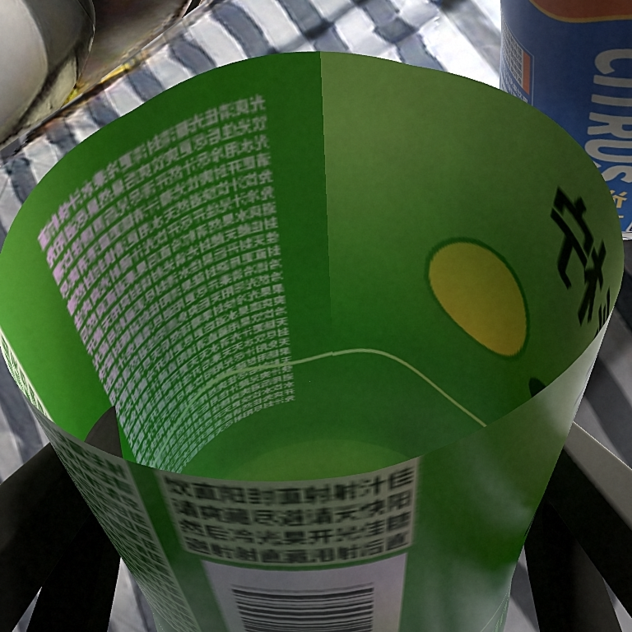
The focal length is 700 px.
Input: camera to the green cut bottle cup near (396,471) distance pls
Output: 2.0 in
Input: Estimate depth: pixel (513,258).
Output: 3.7 in
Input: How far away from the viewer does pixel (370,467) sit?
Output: 6.5 in
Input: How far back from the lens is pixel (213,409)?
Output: 5.2 in
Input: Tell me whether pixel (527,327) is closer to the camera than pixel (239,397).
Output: yep
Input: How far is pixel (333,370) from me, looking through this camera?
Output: 5.3 in
